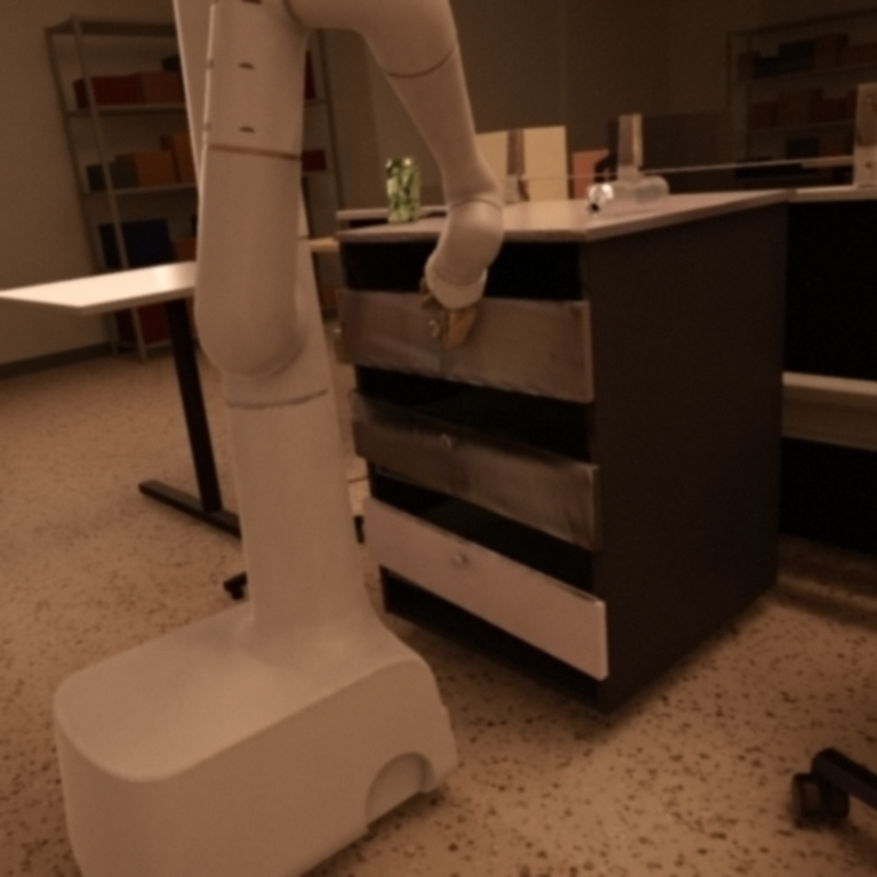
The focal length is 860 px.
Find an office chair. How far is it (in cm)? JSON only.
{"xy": [842, 773], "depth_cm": 122.6}
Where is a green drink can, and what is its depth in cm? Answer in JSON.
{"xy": [400, 180], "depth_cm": 162.0}
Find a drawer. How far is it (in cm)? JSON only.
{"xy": [460, 435], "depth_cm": 149.8}
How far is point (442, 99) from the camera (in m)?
0.982
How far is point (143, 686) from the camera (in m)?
1.236
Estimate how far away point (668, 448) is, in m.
1.446
